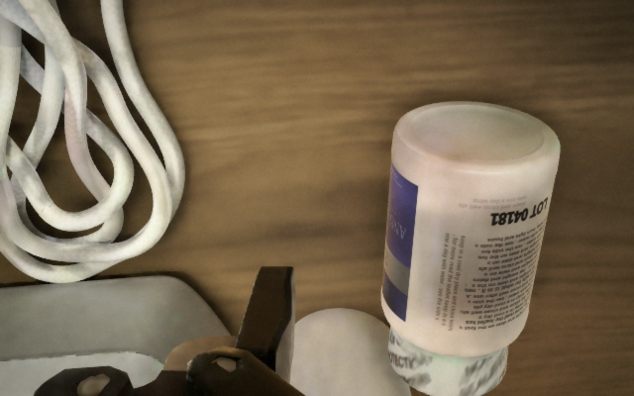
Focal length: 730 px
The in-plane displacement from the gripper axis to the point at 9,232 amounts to 13.9 centimetres to the left and 1.4 centimetres down.
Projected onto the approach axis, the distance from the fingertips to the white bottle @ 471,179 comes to 2.6 centimetres.
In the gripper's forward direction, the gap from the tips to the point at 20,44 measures 5.6 centimetres.
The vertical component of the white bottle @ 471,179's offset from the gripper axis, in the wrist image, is 1.7 centimetres up.
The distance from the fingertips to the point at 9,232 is 15.4 centimetres.
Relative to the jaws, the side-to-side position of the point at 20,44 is 12.4 centimetres to the left.
